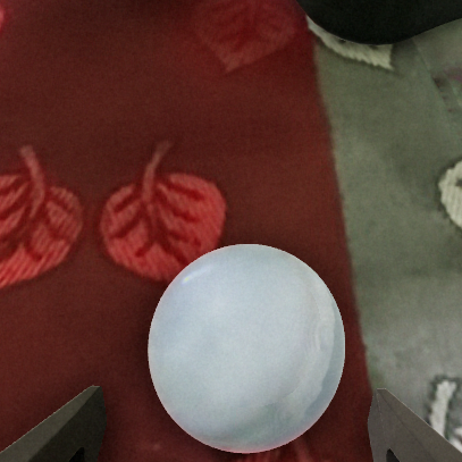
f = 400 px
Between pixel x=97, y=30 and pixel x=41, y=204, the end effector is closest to pixel x=41, y=204.
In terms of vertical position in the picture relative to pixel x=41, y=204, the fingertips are further down.
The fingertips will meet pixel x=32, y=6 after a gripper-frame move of 10.2 centimetres left, 11.0 centimetres up and 14.2 centimetres forward.
